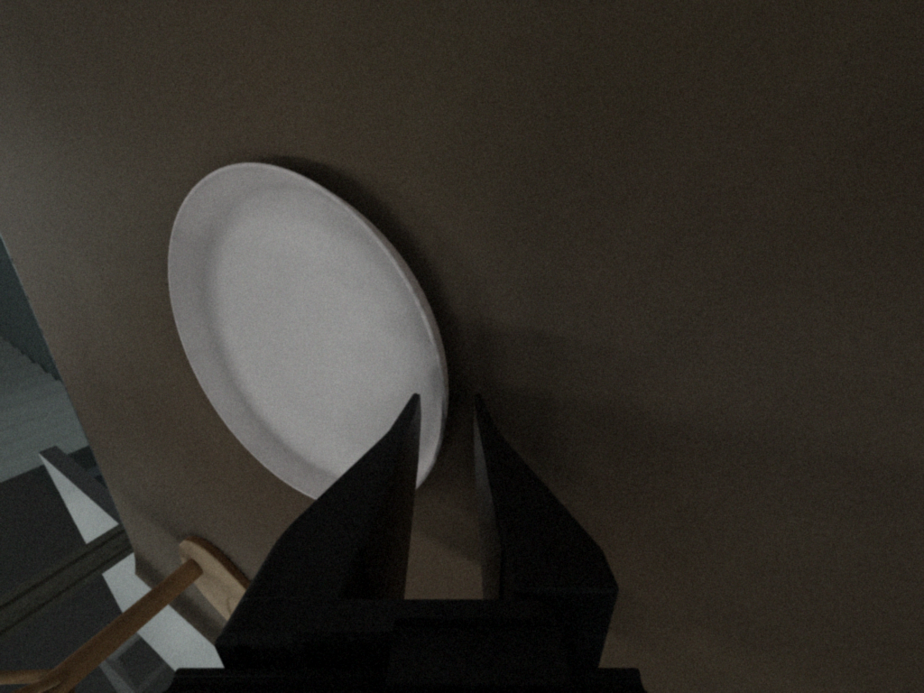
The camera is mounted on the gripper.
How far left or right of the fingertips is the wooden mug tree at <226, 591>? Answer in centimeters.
Maybe 26.9 centimeters to the left.
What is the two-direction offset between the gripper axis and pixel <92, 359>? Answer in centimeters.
It's 36.4 centimeters to the left and 4.9 centimeters down.
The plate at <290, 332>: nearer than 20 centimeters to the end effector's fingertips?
yes
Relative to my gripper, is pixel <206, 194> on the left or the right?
Left, judging by the image.
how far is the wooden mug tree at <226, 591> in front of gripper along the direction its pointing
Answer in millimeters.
Looks like 121 millimeters.
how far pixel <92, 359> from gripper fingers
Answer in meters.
I'd put it at 0.404 meters.
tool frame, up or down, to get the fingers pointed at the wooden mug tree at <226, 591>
Move the gripper down.
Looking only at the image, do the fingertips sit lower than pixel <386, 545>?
No.
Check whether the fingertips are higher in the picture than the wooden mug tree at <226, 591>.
Yes.
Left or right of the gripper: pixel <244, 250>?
Hmm, left.
